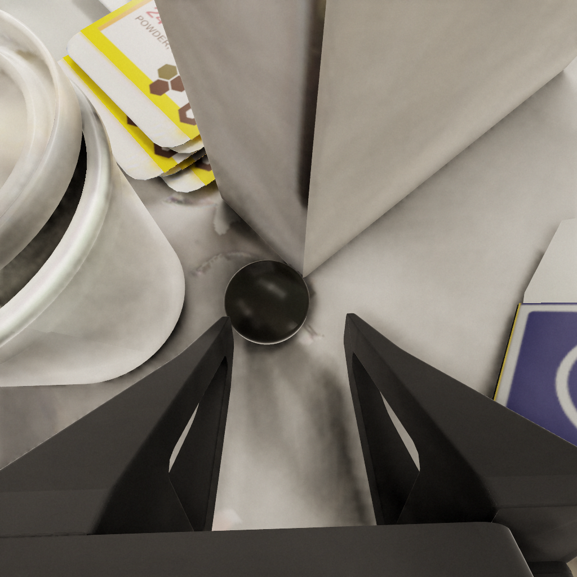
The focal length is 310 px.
> Which is nearest the camera out of the surface at (354, 485) and the surface at (137, 42)? Use a full sentence.
In this photo, of the surface at (354, 485) and the surface at (137, 42), the one closer to the camera is the surface at (354, 485).
> Which is farther away in this picture, the surface at (561, 336) or the surface at (74, 120)? Use a full sentence.
Between the surface at (561, 336) and the surface at (74, 120), the object deeper in the scene is the surface at (561, 336).
> How far does the camera sit from the black cap seen at (274, 296)? Round it. Use a full sentence.
The depth of the black cap seen at (274, 296) is 13 centimeters.
> Less than 20 centimeters from the camera: is that where the surface at (532, 303) is? Return a boolean.
True
> Distance between the surface at (321, 311) and the black cap seen at (274, 296) please
Round it. Use a full sentence.
As the crow flies, the surface at (321, 311) to the black cap seen at (274, 296) is 2 centimeters.
> quick q: the surface at (518, 356) under 20 centimeters from the cam? Return a boolean.
True
> From this vantage point, how far off is the surface at (321, 311)? Round it. Use a full sentence.
From where the picture was taken, the surface at (321, 311) is about 14 centimeters away.
